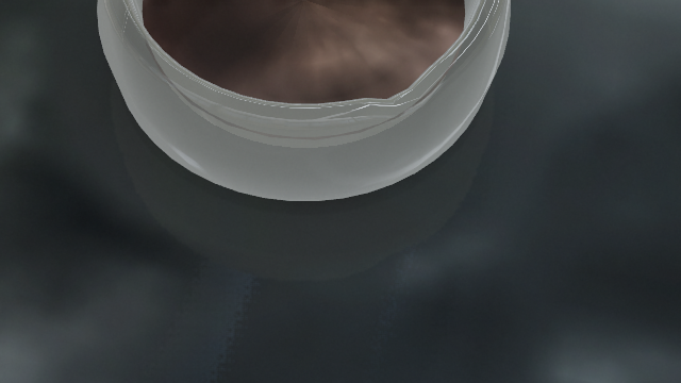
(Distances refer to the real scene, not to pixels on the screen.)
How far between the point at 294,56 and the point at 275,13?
1.5 centimetres

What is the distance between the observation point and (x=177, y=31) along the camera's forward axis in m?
0.417

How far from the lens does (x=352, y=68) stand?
411 mm

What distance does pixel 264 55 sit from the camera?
41.2 centimetres

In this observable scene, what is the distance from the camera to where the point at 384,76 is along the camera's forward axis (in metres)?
0.410

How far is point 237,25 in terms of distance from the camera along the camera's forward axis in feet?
1.368

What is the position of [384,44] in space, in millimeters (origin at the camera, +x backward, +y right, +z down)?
(-415, 11, -37)

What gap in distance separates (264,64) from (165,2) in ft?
0.107

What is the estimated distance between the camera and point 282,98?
0.406m

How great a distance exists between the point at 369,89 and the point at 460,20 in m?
0.033

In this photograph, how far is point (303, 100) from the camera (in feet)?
1.332

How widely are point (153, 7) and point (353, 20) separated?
0.051 m

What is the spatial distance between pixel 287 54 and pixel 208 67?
0.020 meters

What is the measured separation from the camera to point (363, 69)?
411 millimetres

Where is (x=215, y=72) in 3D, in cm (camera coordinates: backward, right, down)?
(-41.0, -3.1, -2.9)

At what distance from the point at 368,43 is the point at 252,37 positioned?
1.14 inches

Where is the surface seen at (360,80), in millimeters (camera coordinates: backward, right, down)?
(-409, 5, -27)

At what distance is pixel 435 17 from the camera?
42.1 centimetres
